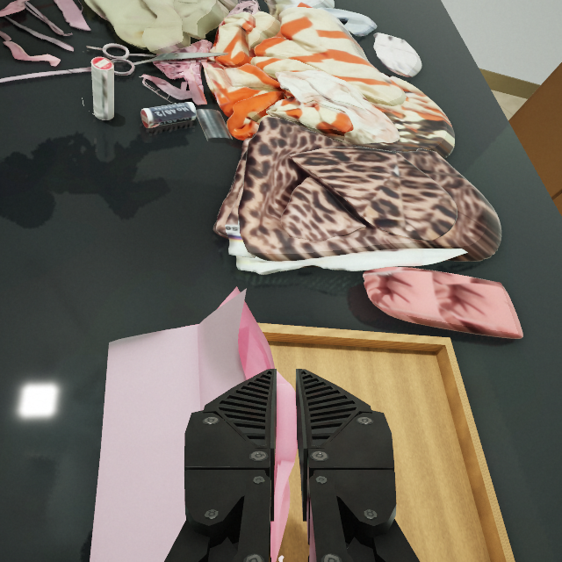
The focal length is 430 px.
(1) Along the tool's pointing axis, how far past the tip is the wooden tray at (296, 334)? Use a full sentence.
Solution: Only counting the approach direction, the wooden tray at (296, 334) is forward of the fingertip plane by 6.8 in.
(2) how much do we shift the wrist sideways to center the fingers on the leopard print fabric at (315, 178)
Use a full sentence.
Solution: The TCP must translate sideways to align with the leopard print fabric at (315, 178), by 1.4 in right.
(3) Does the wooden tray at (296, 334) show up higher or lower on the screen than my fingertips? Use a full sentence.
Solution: In the photo, the wooden tray at (296, 334) appears higher than the fingertips.
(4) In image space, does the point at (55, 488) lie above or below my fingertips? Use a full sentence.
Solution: In the picture, the point at (55, 488) is below the fingertips.
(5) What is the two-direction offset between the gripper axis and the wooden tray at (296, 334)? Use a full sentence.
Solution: The in-plane displacement from the gripper axis to the wooden tray at (296, 334) amounts to 0.4 in right and 0.7 in down.
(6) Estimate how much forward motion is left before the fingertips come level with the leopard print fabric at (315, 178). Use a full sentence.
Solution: The forward distance from the fingertips along the tool axis to the leopard print fabric at (315, 178) is 11.4 in.
